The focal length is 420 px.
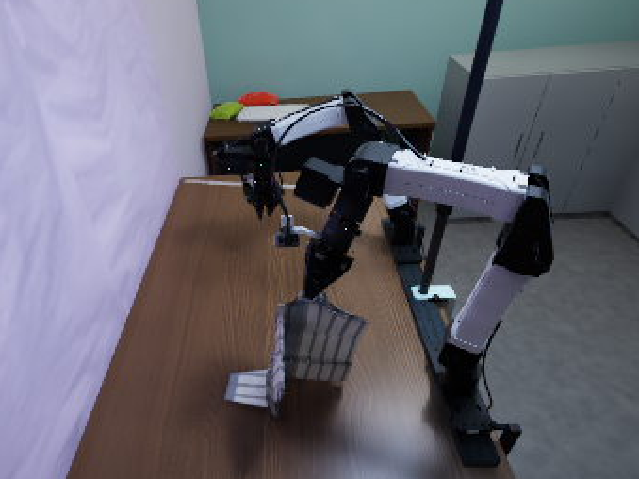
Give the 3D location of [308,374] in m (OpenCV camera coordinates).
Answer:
(-0.032, 0.286, 0.874)

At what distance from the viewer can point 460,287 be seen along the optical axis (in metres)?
2.278

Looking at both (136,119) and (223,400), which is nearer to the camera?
(223,400)

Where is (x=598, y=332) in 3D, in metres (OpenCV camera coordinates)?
(1.195, 0.424, 2.059)

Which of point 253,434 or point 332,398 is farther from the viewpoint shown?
point 332,398

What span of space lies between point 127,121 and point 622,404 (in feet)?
6.666

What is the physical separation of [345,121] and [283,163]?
4.403ft

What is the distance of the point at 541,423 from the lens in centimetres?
167.6

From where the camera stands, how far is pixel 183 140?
185.4 centimetres

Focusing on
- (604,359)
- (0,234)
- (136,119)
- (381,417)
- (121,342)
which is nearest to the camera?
(0,234)

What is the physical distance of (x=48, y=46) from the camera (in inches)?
29.87

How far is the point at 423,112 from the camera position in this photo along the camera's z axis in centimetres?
238.5

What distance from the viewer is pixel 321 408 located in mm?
870

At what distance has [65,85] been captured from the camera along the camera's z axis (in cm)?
81.2

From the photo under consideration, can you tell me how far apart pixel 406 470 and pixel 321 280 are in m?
0.384

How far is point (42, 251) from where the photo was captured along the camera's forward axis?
691 millimetres

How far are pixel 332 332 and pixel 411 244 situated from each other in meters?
0.548
